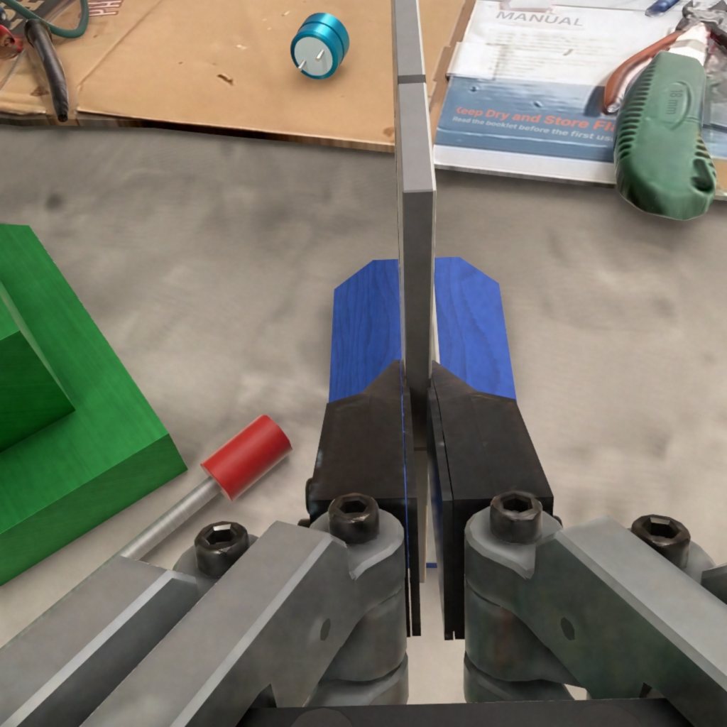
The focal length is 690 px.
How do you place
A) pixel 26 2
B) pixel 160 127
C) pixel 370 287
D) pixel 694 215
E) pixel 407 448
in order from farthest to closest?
pixel 26 2 → pixel 160 127 → pixel 694 215 → pixel 370 287 → pixel 407 448

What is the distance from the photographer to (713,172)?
274 millimetres

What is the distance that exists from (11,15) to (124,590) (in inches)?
19.52

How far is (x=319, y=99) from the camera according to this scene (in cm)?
35.9

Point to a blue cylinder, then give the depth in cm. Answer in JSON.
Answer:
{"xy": [313, 45], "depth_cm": 35.4}

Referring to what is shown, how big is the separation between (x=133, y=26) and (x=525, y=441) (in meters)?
0.42

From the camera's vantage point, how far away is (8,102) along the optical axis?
0.38 m

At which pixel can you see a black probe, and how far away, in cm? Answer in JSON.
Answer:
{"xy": [55, 72], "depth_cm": 37.4}

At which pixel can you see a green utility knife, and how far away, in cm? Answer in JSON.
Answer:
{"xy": [648, 152], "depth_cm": 28.4}

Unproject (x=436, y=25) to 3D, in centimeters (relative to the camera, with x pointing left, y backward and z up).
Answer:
(-4.2, -39.7, 19.4)

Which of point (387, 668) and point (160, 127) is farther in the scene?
point (160, 127)

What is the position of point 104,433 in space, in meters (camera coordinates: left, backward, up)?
(0.081, -0.217, -0.022)

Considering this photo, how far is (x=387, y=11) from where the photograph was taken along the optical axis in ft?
1.35

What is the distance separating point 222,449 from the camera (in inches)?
8.78

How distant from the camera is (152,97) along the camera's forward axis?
14.55 inches

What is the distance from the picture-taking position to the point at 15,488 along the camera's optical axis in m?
0.21

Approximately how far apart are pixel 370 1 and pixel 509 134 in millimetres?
160

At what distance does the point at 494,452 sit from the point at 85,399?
17.5 cm

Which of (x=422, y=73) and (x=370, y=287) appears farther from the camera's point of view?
(x=370, y=287)

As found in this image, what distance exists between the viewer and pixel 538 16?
39.2 cm
